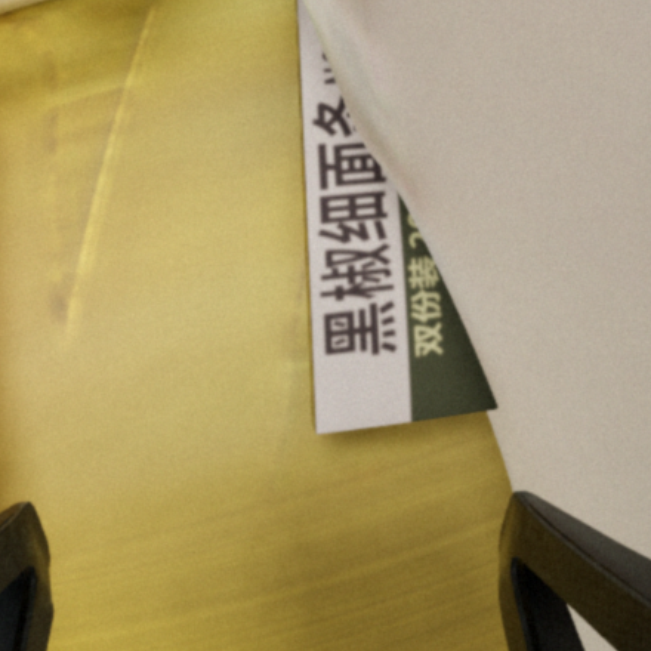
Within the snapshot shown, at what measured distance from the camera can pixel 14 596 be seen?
0.081 metres

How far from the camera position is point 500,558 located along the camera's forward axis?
0.099 metres

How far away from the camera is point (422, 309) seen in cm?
18.5

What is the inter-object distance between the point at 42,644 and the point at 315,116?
174mm

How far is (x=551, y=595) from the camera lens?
87 millimetres

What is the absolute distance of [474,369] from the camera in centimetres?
18.4

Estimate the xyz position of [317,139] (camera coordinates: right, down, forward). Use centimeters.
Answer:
(-0.3, -6.3, 18.8)

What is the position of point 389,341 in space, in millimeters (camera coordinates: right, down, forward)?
(21, 5, 183)

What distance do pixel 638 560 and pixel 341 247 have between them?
137 millimetres

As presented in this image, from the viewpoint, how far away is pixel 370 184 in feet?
0.616

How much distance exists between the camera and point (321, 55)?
192 millimetres

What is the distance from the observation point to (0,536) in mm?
75

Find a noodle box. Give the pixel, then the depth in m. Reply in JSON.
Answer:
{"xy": [352, 216], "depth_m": 0.186}
